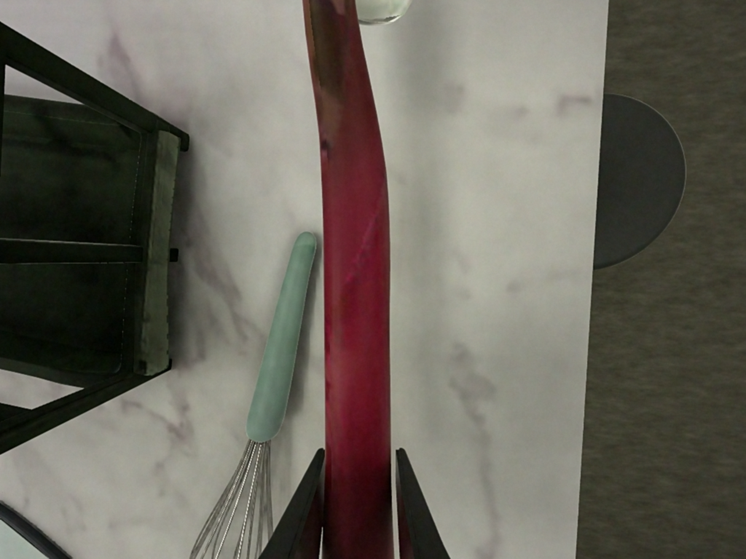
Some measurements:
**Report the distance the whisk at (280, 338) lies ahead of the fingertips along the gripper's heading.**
64 mm

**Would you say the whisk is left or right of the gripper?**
Left

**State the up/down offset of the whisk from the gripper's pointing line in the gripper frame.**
Up: 23 mm

